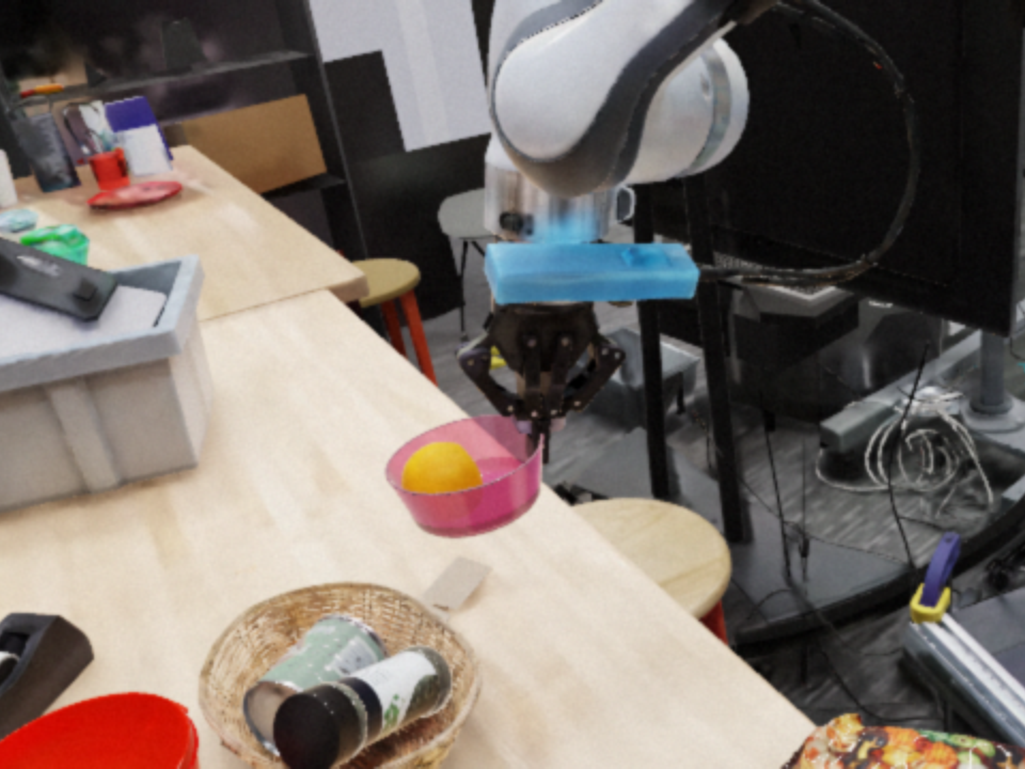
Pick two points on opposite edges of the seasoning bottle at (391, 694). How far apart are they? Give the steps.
Real size ~ 4.4 cm
Opposite edges: (378, 662), (404, 725)
Apparent size = sqrt((404 - 378)**2 + (725 - 662)**2) = 68 px
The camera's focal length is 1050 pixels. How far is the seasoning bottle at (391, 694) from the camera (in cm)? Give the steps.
Depth = focal length * real size / apparent size = 1050 * 4.4 / 68 = 67.9 cm
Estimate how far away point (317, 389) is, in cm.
129.2
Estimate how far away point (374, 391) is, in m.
1.269
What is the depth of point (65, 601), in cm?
93.0
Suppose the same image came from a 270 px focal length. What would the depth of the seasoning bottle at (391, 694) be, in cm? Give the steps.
Depth = focal length * real size / apparent size = 270 * 4.4 / 68 = 17.5 cm
